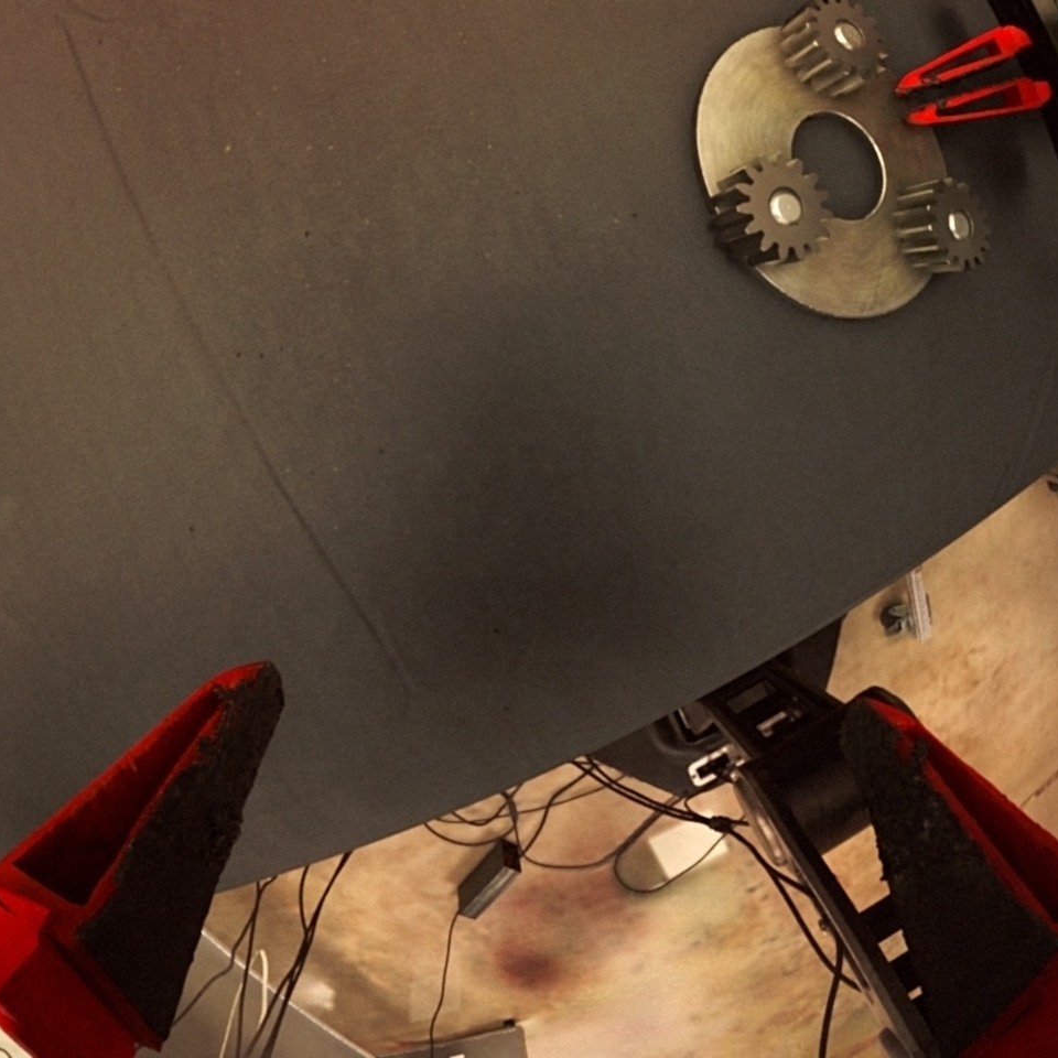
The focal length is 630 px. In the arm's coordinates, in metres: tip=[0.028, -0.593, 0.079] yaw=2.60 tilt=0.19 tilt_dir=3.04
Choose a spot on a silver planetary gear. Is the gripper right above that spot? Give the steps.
Silver planetary gear: at (935, 251)
Spot straight below the gripper: (496, 503)
Gap right in the picture ≈ 0.185 m
Gap up in the picture ≈ 0.122 m
Picture right, in the arm's axes = (cos(yaw), sin(yaw)) = (cos(2.60), sin(2.60)) = (-0.857, 0.516)
Picture up, in the arm's axes = (-sin(yaw), cos(yaw)) = (-0.516, -0.857)
Move = gap right × picture right + gap up × picture up = 0.185 × (-0.857, 0.516) + 0.122 × (-0.516, -0.857) = (-0.221, -0.009) m
Target = tip + move = (0.028, -0.593) + (-0.221, -0.009) = (-0.193, -0.602) m
Distance to move = √((-0.221)² + (-0.009)²) = 0.221 m
Lined up (within 0.02 m)? 0.221 ≥ 0.02, so no
